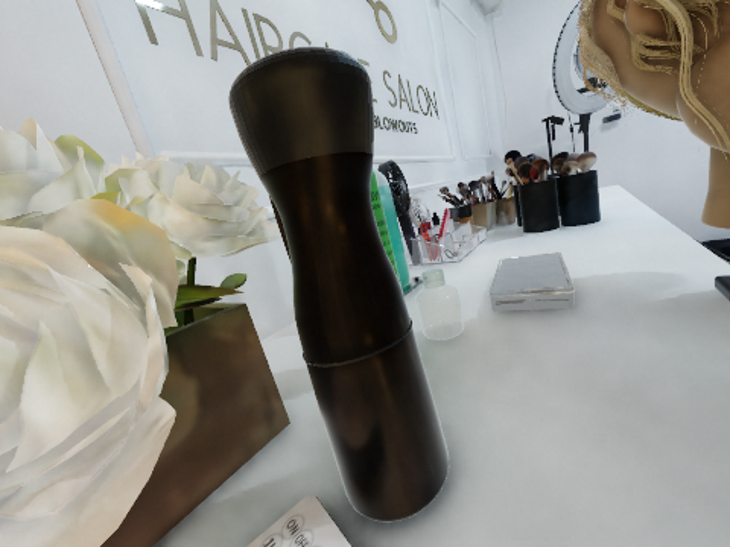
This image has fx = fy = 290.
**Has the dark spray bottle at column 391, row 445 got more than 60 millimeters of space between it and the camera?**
Yes.

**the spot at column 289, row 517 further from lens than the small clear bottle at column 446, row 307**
No.

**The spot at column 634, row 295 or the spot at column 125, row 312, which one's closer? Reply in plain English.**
I'd say the spot at column 125, row 312.

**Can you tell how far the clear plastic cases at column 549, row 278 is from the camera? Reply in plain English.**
Around 271 millimeters.

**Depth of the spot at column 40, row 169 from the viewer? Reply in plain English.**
Estimated at 136 millimeters.

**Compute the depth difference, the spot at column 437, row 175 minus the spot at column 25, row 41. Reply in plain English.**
Close to 715 millimeters.

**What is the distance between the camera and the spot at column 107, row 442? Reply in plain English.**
The camera is 103 millimeters from the spot at column 107, row 442.

